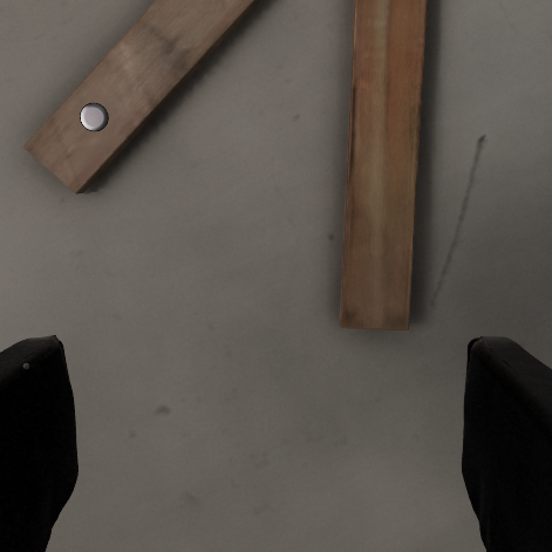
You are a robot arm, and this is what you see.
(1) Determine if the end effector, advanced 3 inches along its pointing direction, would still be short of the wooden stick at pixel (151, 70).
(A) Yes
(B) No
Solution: A
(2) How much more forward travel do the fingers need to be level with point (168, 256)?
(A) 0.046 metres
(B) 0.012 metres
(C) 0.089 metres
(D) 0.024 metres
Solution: C
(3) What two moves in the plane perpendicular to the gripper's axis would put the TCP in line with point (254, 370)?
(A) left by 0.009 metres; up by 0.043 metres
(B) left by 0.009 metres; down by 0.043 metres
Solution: B
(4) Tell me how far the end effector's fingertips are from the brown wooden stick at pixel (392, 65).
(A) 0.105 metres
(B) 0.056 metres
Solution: A
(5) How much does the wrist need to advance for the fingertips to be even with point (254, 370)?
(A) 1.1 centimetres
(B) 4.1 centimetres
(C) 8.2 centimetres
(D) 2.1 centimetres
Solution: C
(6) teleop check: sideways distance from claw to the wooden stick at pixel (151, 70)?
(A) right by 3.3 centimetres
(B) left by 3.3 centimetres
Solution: B
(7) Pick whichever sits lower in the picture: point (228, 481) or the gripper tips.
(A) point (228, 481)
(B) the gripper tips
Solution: A
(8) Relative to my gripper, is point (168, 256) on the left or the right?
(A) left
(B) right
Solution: A
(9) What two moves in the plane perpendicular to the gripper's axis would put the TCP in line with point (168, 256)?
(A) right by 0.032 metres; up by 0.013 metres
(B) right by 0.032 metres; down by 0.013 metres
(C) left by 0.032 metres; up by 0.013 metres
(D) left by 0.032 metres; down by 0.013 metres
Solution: D
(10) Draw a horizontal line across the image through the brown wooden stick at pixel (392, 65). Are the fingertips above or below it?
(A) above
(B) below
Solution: B
